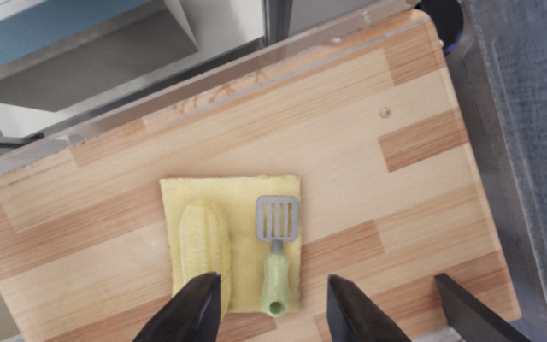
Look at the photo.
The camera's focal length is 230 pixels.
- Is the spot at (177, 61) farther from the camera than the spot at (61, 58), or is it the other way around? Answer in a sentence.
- Between the spot at (177, 61) and the spot at (61, 58), the one lying at greater depth is the spot at (177, 61).
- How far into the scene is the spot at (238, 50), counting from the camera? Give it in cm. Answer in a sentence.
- The spot at (238, 50) appears at a camera distance of 68.2 cm.
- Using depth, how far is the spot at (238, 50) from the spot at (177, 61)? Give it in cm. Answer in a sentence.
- From the spot at (238, 50) to the spot at (177, 61) it is 24.2 cm.
